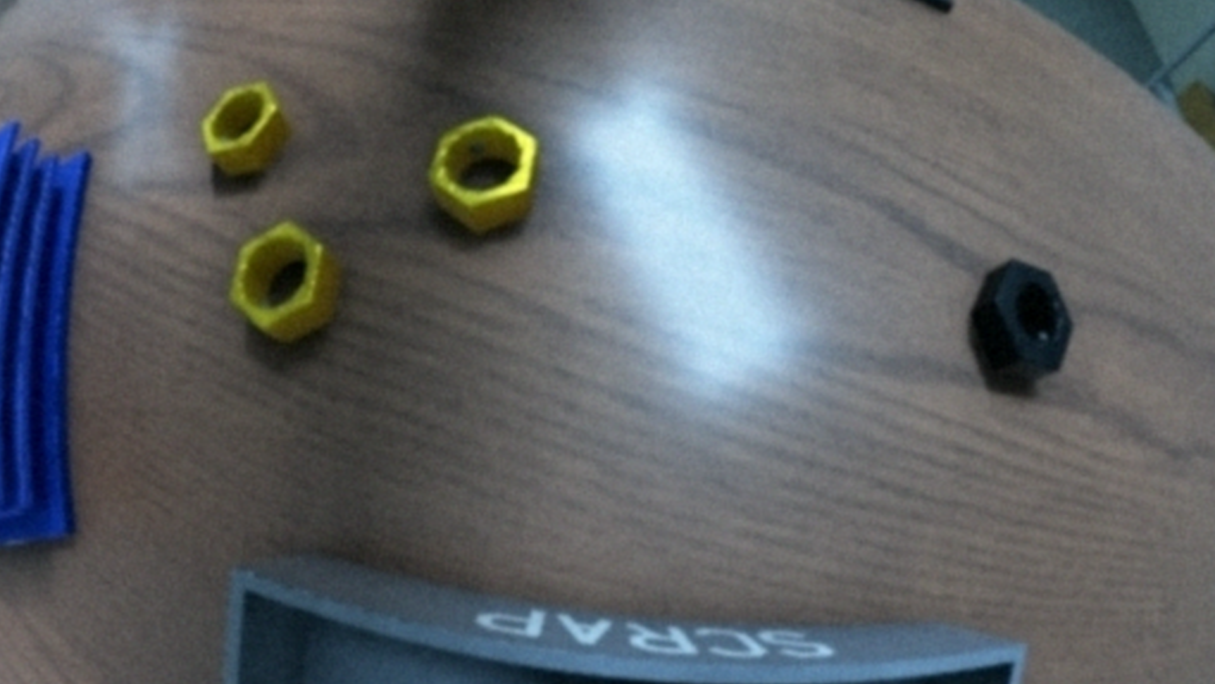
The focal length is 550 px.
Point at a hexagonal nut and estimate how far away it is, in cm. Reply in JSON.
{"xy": [489, 141], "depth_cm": 16.2}
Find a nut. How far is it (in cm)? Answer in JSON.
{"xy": [1027, 353], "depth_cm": 14.2}
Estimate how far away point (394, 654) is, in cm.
12.3
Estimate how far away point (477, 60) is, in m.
0.185
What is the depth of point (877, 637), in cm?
11.7
